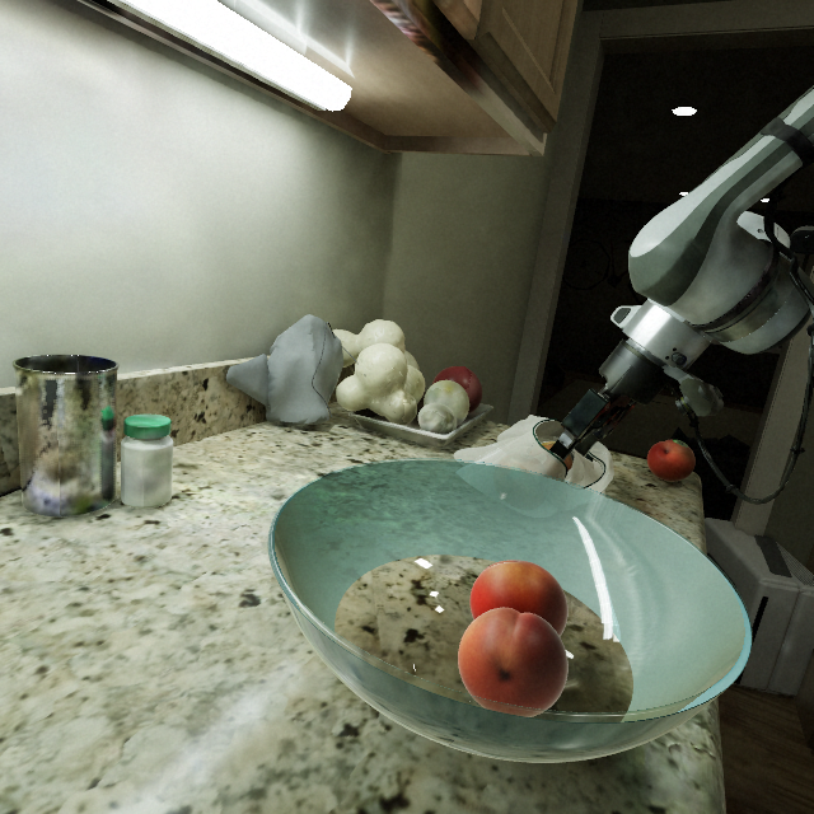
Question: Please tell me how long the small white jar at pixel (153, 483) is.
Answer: 7cm.

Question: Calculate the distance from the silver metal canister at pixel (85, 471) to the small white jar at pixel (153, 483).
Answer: 6cm.

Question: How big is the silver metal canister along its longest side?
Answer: 16cm.

